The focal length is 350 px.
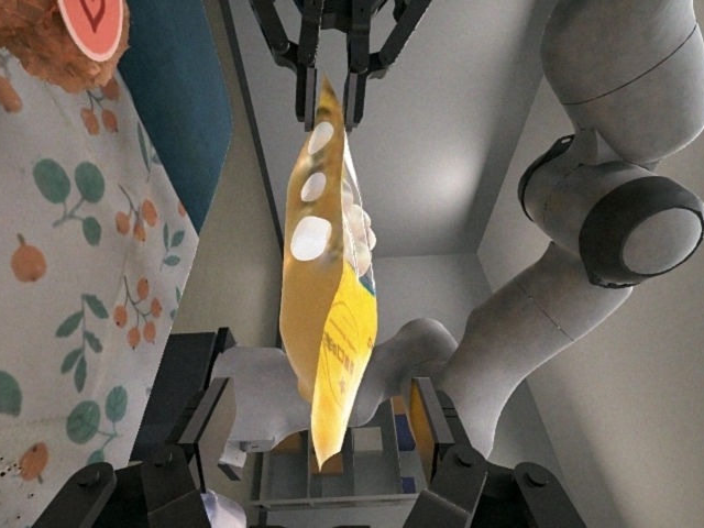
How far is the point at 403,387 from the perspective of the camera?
540mm

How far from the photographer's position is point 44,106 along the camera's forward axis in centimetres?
24.2

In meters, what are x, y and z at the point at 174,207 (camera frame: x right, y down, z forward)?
(-0.221, -0.070, 0.428)

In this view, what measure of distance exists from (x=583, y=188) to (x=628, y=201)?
0.052 meters

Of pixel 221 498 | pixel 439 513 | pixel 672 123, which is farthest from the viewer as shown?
pixel 221 498

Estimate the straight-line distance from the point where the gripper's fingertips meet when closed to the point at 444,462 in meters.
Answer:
0.063

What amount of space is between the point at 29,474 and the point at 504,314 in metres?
0.481

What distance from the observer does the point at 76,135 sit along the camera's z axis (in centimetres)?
27.1

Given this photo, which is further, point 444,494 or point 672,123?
point 672,123

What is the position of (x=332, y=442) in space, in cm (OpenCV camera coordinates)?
(-1.0, 8.6, 16.8)

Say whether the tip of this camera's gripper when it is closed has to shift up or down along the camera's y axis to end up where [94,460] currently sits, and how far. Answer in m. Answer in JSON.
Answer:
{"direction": "down", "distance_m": 0.100}

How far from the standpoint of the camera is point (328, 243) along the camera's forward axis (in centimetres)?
20.4

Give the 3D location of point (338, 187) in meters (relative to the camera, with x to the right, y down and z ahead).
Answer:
(-0.009, -0.047, 0.217)

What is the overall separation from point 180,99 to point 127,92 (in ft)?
0.445

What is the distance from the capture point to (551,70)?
35.0 centimetres

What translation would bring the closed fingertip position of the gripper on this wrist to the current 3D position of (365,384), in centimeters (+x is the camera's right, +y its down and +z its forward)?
(3.2, 11.7, 35.1)

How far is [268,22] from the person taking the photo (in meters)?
0.228

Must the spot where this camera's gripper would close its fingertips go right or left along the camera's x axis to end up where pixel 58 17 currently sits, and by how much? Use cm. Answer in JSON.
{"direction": "left", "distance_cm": 11.0}

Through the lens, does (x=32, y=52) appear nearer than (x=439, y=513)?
No

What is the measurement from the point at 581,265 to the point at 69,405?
0.505m

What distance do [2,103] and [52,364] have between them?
17.1cm

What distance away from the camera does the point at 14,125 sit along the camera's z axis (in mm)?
218

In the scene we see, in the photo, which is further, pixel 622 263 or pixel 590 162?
pixel 590 162

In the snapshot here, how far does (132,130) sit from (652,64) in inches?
18.83

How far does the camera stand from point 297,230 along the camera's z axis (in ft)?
0.663

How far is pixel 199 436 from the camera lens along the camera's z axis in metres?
0.115

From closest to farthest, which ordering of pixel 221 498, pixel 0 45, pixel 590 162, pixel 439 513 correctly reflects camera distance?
pixel 439 513
pixel 0 45
pixel 590 162
pixel 221 498
